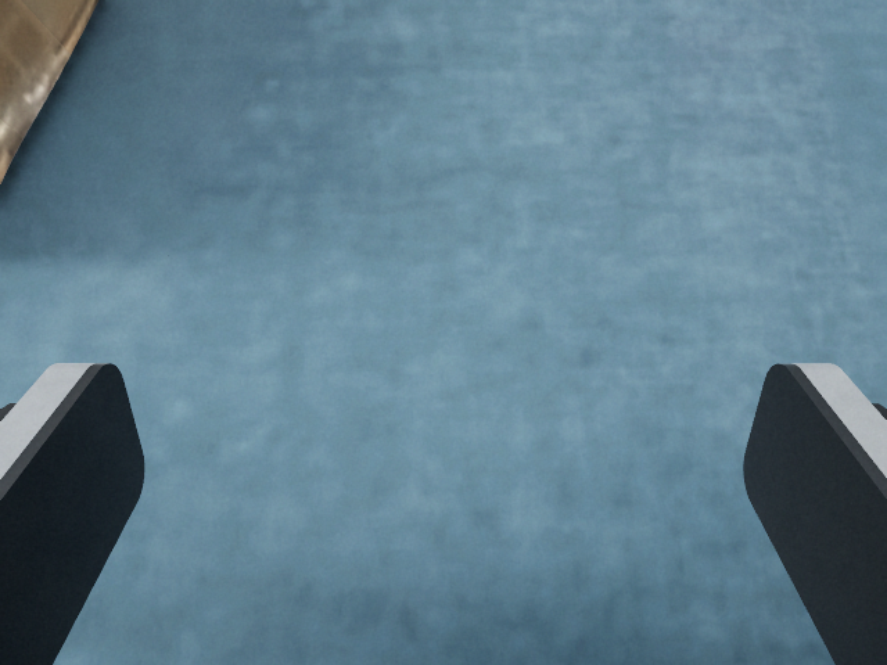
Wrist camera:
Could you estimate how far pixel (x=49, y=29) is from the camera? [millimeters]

255

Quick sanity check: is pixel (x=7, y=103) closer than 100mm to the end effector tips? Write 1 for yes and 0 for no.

0

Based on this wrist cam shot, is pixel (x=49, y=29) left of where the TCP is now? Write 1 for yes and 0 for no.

1

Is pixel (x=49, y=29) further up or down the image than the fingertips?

up

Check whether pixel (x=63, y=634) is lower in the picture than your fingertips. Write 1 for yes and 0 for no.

1

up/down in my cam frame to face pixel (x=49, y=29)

up

